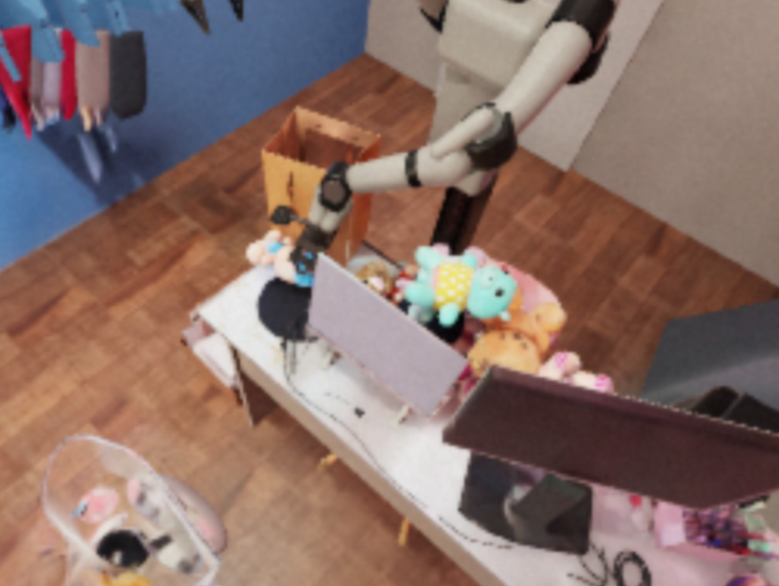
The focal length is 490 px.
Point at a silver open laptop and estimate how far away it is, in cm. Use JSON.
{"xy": [378, 341], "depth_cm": 92.5}
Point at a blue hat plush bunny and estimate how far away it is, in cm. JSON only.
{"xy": [275, 254], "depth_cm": 119.2}
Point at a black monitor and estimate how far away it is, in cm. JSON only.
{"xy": [705, 475], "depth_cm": 72.5}
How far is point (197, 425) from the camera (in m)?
1.859
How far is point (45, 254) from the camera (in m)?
2.209
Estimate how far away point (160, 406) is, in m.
1.887
